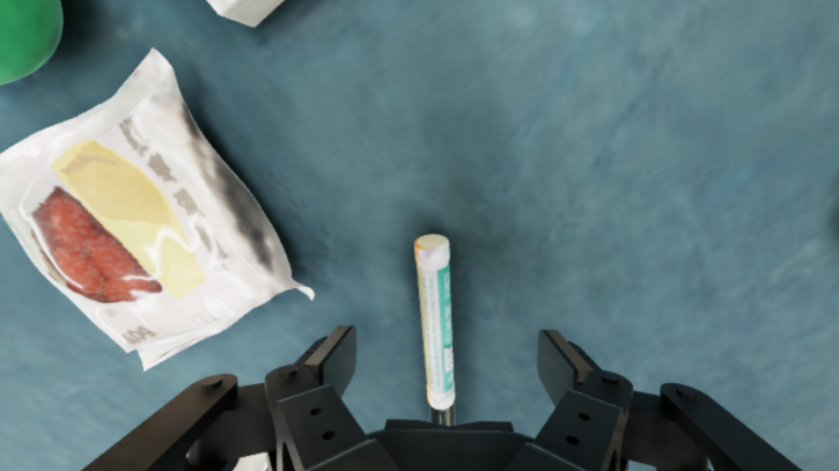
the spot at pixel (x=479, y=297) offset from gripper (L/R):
Right by 1.7 centimeters.
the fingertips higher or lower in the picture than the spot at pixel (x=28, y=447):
Higher.
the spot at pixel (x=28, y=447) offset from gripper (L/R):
Left by 26.8 centimeters.
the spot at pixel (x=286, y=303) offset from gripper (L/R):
Left by 8.3 centimeters.
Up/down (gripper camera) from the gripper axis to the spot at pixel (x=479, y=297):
Up.
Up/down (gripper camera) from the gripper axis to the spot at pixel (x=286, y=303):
Up.
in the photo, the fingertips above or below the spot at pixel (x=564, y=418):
Above.
